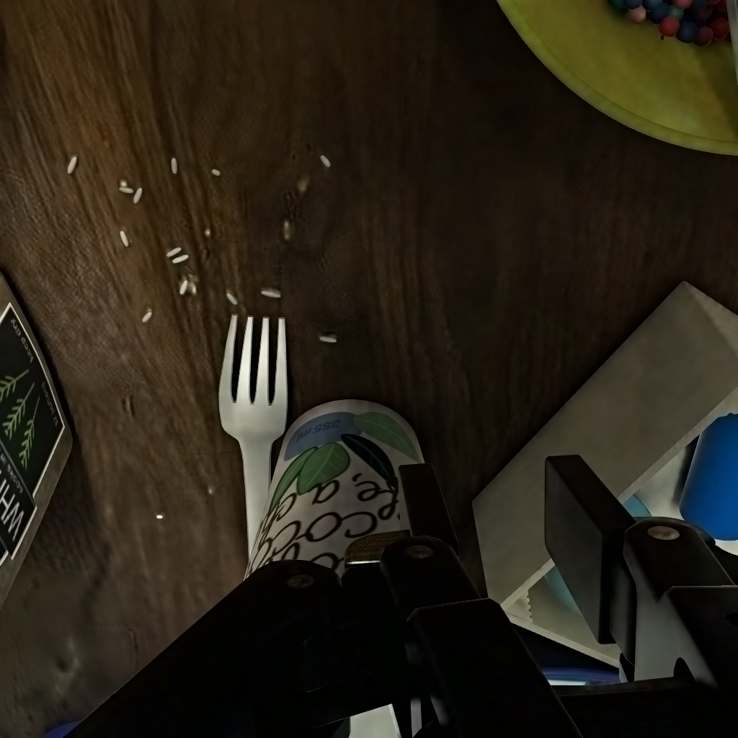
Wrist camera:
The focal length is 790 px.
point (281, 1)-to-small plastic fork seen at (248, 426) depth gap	73 mm
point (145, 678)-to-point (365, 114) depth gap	164 mm
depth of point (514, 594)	298 mm
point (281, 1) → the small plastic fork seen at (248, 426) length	153 mm
